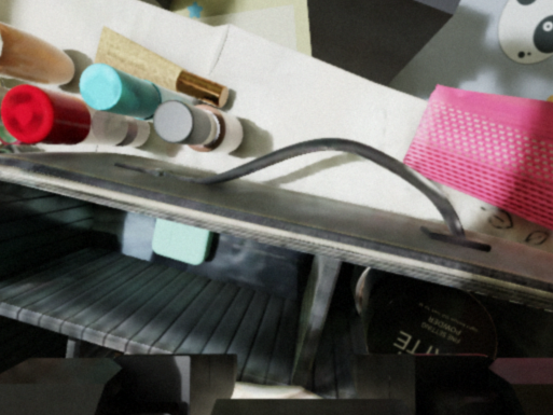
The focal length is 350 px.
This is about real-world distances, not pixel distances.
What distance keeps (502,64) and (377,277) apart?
24.92 inches

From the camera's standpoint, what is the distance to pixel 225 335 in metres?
0.26

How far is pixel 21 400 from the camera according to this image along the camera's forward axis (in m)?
0.09

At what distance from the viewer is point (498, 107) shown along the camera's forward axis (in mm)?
300

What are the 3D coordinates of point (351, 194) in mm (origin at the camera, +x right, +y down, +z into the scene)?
(72, -12, 330)

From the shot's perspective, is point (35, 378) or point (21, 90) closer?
point (35, 378)

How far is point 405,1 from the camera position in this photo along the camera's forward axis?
1.013 ft

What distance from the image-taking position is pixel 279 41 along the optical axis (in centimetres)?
70.0

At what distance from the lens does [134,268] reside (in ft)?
1.09

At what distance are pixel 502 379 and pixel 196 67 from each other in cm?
32.7

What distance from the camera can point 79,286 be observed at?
27.8cm

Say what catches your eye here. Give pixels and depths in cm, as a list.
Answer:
- foundation bottle (40,56): 29.5 cm

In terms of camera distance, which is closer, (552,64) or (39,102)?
(39,102)

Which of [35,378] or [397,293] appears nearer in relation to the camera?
[35,378]

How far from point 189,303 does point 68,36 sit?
284 mm

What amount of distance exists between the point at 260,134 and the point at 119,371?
261 mm

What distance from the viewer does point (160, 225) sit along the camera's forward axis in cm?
32.8

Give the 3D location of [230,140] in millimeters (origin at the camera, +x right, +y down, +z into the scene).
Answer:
(-39, -56, 294)
